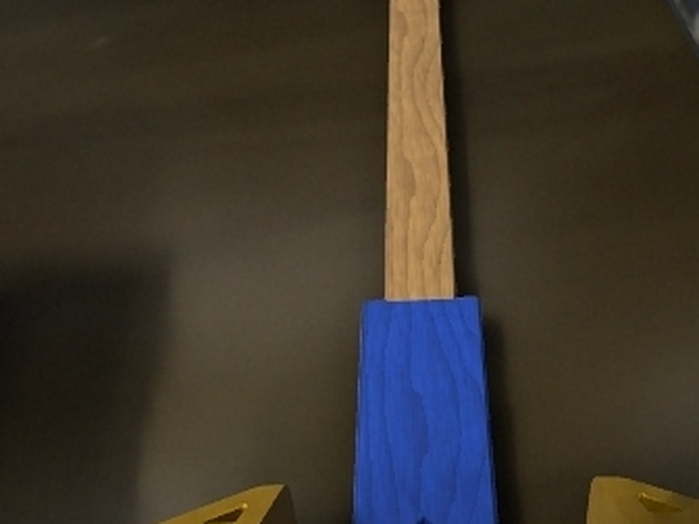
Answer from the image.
**Question:** How far do the arm's fingertips sit from the spot at pixel [248, 28]?
**Answer:** 7.1 inches.

